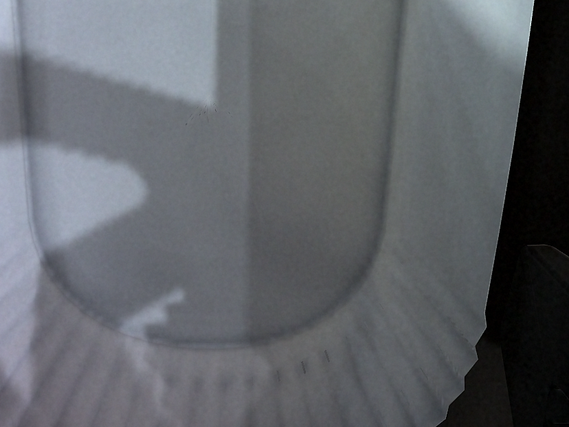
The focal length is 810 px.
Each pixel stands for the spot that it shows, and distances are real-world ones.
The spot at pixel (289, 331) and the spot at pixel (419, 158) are 0.033 metres apart.
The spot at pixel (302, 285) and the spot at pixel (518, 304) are 0.036 metres apart.
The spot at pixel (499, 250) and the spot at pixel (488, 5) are 0.043 metres apart.
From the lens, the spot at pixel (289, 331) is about 0.117 metres away.
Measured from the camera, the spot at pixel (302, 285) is 0.115 metres away.
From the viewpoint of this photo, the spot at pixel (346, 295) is 0.115 metres away.
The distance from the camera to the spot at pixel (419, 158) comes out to 0.100 metres.
